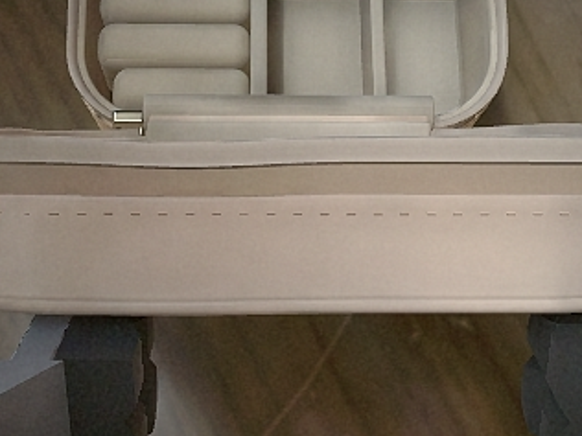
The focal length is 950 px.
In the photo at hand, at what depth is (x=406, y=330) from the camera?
237mm

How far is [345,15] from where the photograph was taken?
9.75 inches

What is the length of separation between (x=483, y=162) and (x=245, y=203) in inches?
1.13

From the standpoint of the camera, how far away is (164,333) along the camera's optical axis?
0.778 ft

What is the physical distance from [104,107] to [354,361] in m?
0.09

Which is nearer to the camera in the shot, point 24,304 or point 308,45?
point 24,304

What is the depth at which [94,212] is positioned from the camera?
113 millimetres

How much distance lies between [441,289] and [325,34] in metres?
0.14

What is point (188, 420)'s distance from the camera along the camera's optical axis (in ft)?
0.76

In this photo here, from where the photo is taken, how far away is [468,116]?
0.701 ft

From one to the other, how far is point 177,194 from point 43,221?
1.6 cm

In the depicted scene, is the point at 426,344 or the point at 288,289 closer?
the point at 288,289

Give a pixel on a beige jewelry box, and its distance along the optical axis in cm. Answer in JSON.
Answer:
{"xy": [207, 192], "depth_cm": 11.3}

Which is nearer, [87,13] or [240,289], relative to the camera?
[240,289]

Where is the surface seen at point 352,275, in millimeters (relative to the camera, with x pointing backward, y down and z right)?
(-115, 7, 7)

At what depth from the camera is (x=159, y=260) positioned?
0.374 ft

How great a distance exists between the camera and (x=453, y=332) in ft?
0.78

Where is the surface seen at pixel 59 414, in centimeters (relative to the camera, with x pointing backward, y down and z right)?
(-11.2, 2.3, -2.8)
